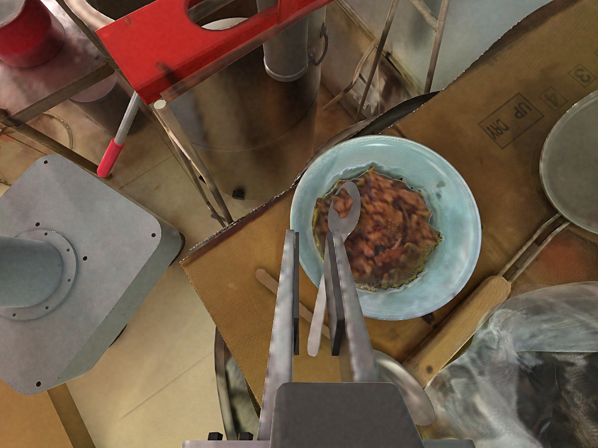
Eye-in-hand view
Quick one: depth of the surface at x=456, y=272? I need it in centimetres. 24.9
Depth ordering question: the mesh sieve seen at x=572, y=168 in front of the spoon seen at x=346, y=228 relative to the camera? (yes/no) No
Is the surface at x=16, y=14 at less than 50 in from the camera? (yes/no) Yes
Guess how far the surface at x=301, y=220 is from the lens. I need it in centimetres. 26.1
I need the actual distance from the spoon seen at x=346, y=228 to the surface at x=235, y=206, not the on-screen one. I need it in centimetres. 97.2
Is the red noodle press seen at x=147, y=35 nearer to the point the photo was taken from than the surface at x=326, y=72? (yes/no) Yes
